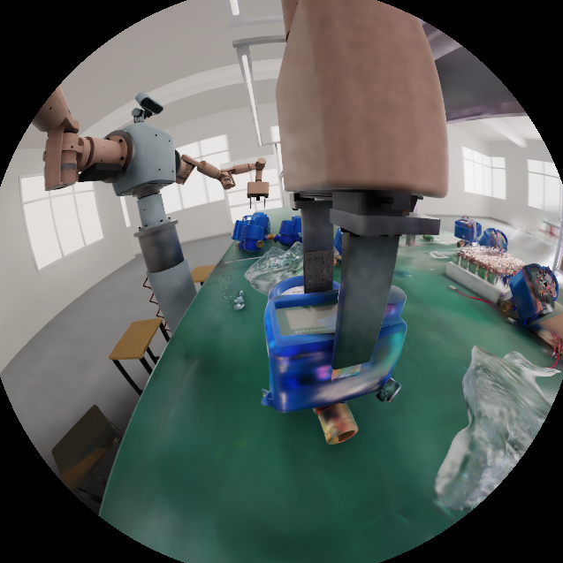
Operator: Please give distance of the stool at (140, 338) from the spot at (323, 85). Answer in mm.
Robot: 1179
Operator: Please give distance of the spot at (336, 399) from the blue meter at (513, 284). Answer in mm.
Robot: 466
Operator: Please give distance of the spot at (465, 269) from the spot at (335, 418). Answer in mm.
Robot: 534
Operator: Please give distance of the spot at (292, 403) from the spot at (157, 271). Answer in mm.
Robot: 694
Operator: Checking: how far is the spot at (465, 269) from my camera right now in mm?
Robot: 390
Operator: Find the distance between the spot at (157, 271) and the camera. Answer in mm.
Robot: 644
